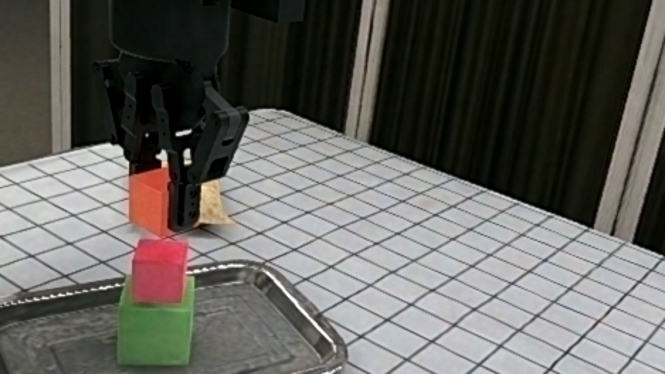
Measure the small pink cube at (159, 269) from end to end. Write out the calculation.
True size ≈ 4.7 cm
Opposite edges: (157, 303), (161, 239)
Apparent size = √((161 − 157)² + (303 − 239)²) = 64 px
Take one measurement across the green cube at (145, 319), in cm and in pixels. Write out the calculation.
True size ≈ 5.2 cm
Opposite edges: (117, 318), (192, 322)
Apparent size = √((192 − 117)² + (322 − 318)²) = 75 px
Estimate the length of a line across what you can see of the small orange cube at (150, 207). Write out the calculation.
True size ≈ 4.4 cm
Opposite edges: (146, 171), (153, 233)
Apparent size = √((153 − 146)² + (233 − 171)²) = 62 px
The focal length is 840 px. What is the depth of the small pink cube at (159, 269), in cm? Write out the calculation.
Distance = focal length × true size / apparent size = 840 × 4.7 / 64 = 61.7 cm
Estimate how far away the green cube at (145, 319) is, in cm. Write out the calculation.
Distance = focal length × true size / apparent size = 840 × 5.2 / 75 = 58.2 cm
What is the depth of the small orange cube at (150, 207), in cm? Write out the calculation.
Distance = focal length × true size / apparent size = 840 × 4.4 / 62 = 59.6 cm
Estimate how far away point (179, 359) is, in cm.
62.6
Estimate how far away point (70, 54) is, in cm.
135.7
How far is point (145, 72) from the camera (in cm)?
55.7
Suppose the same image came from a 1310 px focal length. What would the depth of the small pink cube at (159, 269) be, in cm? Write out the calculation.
Distance = focal length × true size / apparent size = 1310 × 4.7 / 64 = 96.2 cm
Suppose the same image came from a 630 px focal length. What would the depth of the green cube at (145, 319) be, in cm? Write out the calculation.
Distance = focal length × true size / apparent size = 630 × 5.2 / 75 = 43.7 cm
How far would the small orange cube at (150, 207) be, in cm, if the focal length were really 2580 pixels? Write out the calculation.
Distance = focal length × true size / apparent size = 2580 × 4.4 / 62 = 183.1 cm
